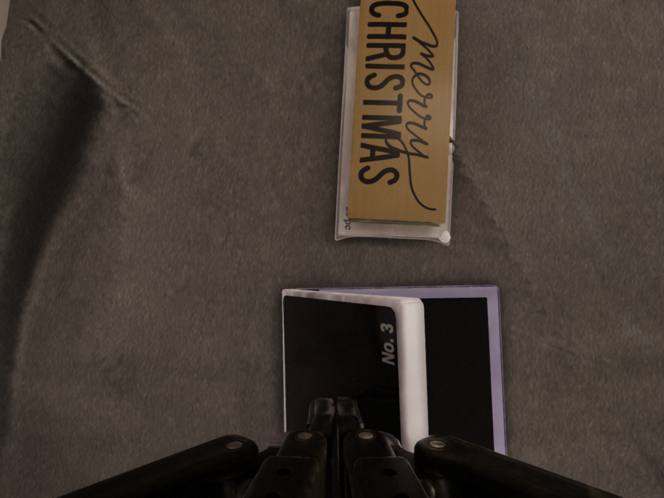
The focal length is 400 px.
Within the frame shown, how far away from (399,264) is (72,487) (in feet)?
0.782

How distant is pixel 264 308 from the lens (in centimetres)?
24.6

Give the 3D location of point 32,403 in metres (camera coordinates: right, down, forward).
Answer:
(-0.185, 0.096, 0.248)

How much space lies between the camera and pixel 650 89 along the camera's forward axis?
236 millimetres

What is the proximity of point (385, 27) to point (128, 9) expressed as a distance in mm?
167

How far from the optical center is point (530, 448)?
0.752 ft

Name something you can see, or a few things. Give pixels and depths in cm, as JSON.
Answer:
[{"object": "wooden block", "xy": [403, 39], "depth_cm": 21.7}]

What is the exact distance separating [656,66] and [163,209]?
12.18 inches

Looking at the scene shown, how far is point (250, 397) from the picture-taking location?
239 mm

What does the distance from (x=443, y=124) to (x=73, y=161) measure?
0.227 metres

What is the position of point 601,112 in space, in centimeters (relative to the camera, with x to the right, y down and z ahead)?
(15.9, -8.0, 23.6)

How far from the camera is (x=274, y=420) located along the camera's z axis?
23.8cm

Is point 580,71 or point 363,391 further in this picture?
point 580,71

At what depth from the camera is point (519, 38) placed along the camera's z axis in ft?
0.792

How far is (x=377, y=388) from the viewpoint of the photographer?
0.465ft

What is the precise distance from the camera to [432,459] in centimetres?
9.9

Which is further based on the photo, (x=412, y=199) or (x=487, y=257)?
(x=487, y=257)
